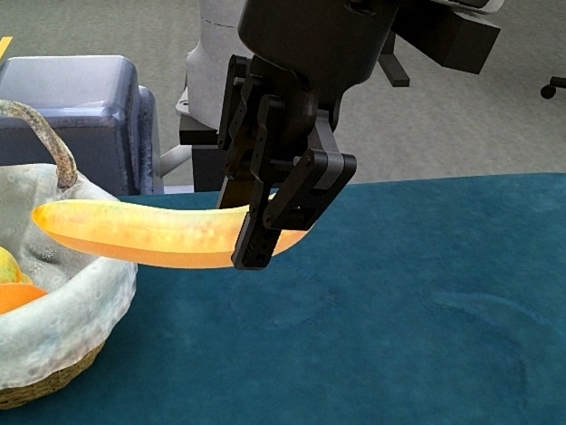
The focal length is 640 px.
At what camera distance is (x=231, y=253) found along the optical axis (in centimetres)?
38.1

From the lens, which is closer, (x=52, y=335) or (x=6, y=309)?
(x=52, y=335)

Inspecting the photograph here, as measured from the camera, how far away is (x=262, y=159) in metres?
0.34

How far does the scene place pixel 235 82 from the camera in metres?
0.39

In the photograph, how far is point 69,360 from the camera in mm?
466

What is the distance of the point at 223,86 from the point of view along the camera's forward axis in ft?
2.66

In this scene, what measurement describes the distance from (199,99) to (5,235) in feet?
1.11

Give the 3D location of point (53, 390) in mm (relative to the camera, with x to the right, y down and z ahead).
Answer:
(-185, 143, 520)

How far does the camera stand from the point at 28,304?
0.45m

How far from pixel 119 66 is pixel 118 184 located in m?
0.18

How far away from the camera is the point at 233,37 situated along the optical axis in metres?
0.77

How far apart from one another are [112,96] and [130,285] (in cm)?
44.7

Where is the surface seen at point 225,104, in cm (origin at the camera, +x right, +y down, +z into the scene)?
(-3.6, -6.7, 40.3)

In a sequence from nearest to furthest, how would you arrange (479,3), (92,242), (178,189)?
(479,3)
(92,242)
(178,189)

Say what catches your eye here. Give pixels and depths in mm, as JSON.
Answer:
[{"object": "yellow banana", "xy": [202, 229], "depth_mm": 377}]

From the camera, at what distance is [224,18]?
763 millimetres

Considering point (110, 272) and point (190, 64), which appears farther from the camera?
point (190, 64)

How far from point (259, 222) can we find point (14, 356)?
0.21m
